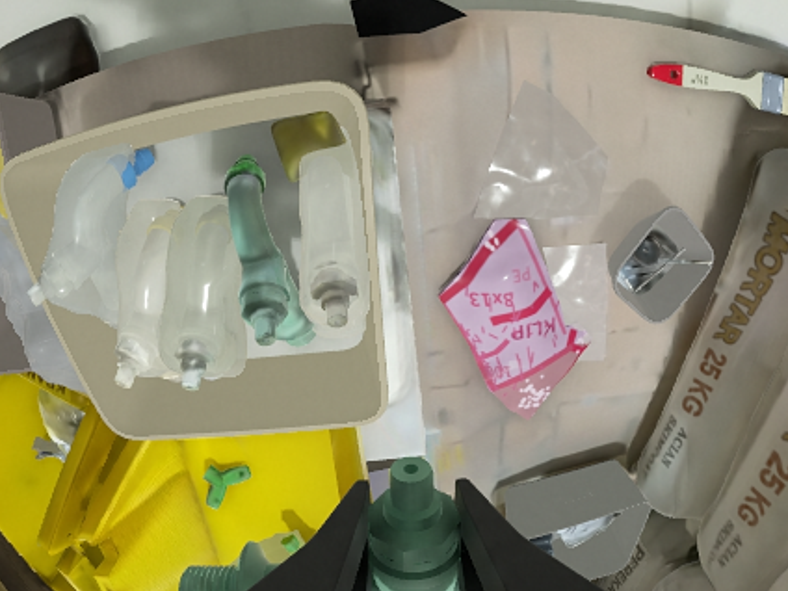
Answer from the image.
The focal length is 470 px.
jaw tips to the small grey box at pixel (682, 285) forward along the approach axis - 258 mm.
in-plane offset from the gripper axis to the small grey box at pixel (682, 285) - 245 mm right, 23 mm down.
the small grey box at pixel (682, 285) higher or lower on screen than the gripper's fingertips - Higher.
